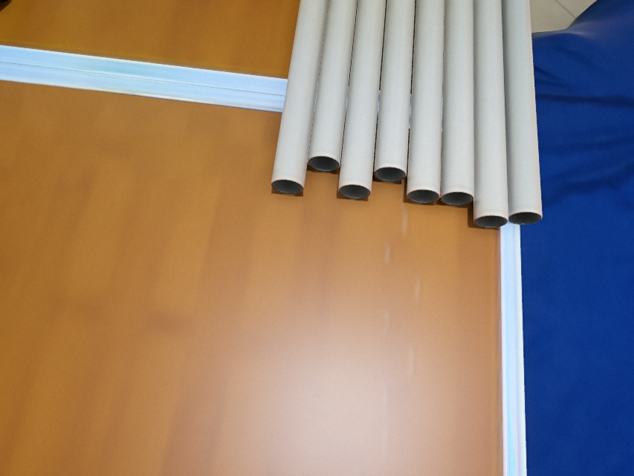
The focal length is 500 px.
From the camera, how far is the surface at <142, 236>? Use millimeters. 240 mm.
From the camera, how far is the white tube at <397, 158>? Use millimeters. 238 mm.
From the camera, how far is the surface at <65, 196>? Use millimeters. 247 mm.
